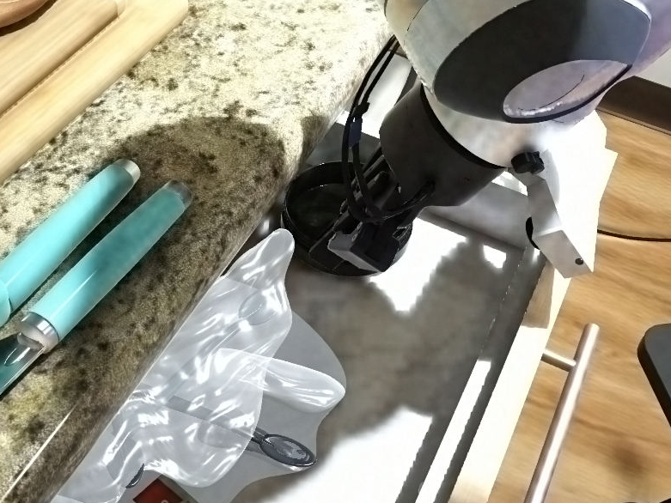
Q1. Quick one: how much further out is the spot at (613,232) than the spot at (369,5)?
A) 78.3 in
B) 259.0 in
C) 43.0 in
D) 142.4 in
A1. C

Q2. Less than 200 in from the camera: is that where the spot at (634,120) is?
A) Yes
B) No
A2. A

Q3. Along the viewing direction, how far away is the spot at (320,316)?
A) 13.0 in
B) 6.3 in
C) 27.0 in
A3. C

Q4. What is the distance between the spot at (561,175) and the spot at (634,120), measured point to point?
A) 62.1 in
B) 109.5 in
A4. A

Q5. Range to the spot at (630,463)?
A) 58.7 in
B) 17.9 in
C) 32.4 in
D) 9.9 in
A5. A

